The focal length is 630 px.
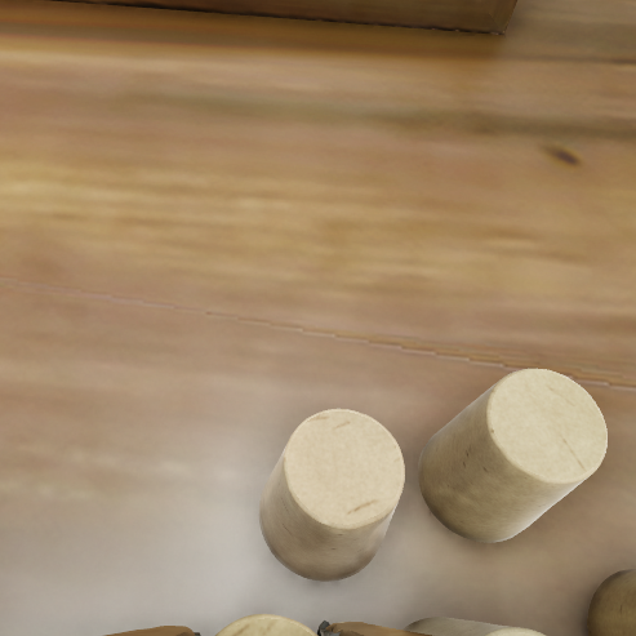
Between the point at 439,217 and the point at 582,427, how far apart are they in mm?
67

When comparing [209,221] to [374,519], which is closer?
[374,519]

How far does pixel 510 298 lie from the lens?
5.26 inches

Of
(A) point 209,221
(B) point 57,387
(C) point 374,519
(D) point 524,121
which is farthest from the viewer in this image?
(D) point 524,121

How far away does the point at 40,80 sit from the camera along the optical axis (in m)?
0.153

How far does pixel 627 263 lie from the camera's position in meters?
0.140

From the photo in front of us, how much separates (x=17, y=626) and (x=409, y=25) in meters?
0.166

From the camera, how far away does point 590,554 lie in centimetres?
11.0

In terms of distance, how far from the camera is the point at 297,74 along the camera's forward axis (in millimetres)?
161

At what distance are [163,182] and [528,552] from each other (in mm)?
104

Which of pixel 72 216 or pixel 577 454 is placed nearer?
pixel 577 454

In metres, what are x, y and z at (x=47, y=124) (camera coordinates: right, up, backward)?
(-0.066, 0.047, -0.146)

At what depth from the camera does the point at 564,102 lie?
164 mm

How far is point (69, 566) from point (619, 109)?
0.162m

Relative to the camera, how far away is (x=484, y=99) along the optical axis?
0.162 metres

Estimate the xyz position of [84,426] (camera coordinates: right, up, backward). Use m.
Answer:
(-0.043, -0.020, -0.112)

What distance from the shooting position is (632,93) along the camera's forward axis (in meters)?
0.167
